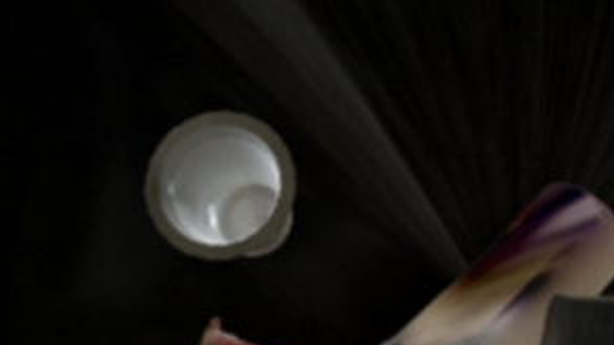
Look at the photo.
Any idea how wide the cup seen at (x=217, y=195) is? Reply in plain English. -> I'd say 4.0 cm.
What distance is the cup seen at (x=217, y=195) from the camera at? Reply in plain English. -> About 18.6 cm from the camera.
